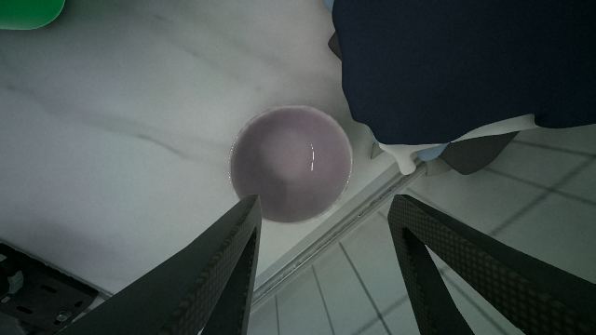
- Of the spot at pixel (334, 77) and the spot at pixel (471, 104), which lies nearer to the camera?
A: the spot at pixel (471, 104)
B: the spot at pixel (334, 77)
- A
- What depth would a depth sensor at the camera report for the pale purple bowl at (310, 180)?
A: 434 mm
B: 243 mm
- B
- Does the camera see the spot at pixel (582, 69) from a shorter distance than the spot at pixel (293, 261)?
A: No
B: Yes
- B
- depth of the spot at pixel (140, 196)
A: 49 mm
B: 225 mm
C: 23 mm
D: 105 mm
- B
